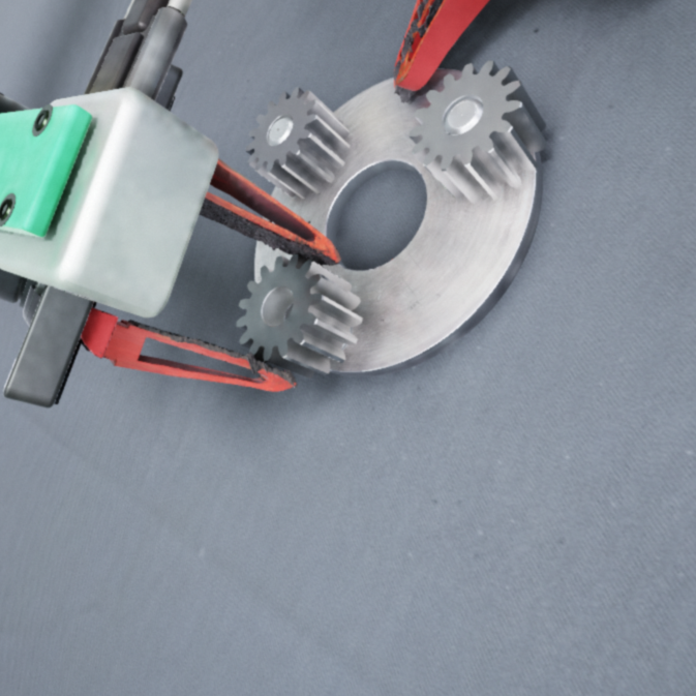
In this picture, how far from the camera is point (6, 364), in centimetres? 43.5
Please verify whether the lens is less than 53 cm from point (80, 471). yes
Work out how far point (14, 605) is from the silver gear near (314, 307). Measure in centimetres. 27.2
